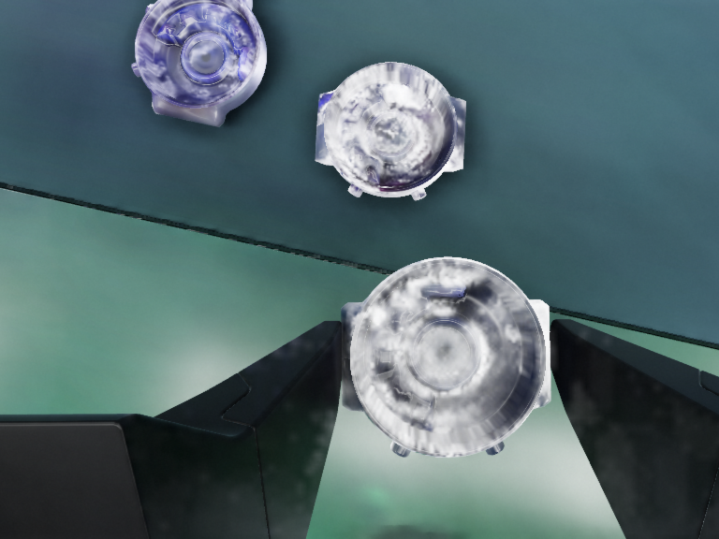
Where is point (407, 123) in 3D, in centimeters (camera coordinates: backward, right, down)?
(-16.2, 1.7, -5.2)

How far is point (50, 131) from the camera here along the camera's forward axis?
0.180 meters

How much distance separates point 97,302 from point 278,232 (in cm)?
6.8

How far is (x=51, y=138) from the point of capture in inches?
7.06

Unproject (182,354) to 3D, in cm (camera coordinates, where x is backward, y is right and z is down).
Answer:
(-16.7, -6.2, 3.0)

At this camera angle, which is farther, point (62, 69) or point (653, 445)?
point (62, 69)

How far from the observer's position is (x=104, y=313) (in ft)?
0.558

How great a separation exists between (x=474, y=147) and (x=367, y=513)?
0.134 m

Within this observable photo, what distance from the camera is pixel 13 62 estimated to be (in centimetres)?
18.2

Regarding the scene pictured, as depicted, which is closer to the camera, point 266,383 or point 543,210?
point 266,383

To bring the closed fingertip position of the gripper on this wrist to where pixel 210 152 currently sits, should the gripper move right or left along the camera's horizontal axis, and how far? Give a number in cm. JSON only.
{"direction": "left", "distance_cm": 7.3}

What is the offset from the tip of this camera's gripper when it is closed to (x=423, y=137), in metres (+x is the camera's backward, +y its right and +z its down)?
(-0.055, 0.005, -0.064)

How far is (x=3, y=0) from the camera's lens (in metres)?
0.184

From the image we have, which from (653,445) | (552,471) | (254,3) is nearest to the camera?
(653,445)

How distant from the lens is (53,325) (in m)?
0.172

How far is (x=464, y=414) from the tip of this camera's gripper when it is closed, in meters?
0.019

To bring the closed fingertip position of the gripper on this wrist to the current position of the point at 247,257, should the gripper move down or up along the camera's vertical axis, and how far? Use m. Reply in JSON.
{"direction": "up", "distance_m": 0.021}

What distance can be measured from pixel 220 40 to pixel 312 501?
15.7 cm

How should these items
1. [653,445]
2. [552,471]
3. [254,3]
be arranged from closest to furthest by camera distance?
1. [653,445]
2. [552,471]
3. [254,3]

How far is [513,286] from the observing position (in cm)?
10.3

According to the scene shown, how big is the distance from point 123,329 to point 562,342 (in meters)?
0.146

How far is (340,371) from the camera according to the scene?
10.3cm

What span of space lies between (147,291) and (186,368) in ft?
0.101

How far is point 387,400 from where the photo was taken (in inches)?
4.23

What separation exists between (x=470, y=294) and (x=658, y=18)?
13.7cm

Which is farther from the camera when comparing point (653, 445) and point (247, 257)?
point (247, 257)

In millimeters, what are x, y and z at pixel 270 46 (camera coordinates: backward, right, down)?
(-173, -33, -83)
